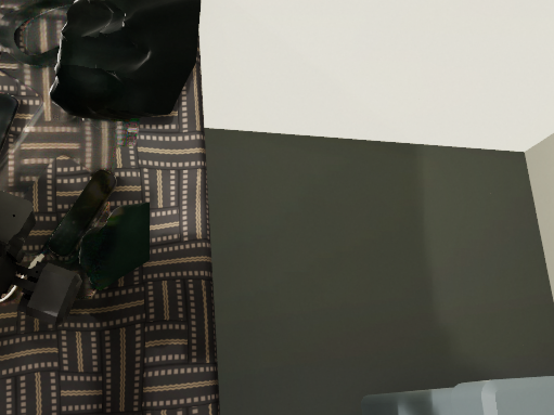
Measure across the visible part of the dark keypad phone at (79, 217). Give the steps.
Real span: about 13.1 cm
Edges: (56, 253), (110, 172)
Span in pixels = sqrt((110 - 56)^2 + (253 - 172)^2) = 97 px
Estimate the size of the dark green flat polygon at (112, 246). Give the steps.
Real span: about 10.5 cm
Edges: (81, 266), (149, 224)
Span in pixels = sqrt((149 - 81)^2 + (266 - 224)^2) = 80 px
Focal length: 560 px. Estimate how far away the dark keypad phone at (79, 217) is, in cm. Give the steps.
Depth = focal length * real span / span in pixels = 560 * 13.1 / 97 = 75.6 cm
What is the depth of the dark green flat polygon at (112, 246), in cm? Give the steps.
Depth = focal length * real span / span in pixels = 560 * 10.5 / 80 = 73.5 cm
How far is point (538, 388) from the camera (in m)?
0.846
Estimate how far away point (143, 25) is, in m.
0.756
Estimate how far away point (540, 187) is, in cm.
146.9
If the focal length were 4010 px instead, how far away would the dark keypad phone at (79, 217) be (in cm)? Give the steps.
Depth = focal length * real span / span in pixels = 4010 * 13.1 / 97 = 541.6 cm
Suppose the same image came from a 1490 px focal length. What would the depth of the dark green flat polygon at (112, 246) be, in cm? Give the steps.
Depth = focal length * real span / span in pixels = 1490 * 10.5 / 80 = 195.6 cm
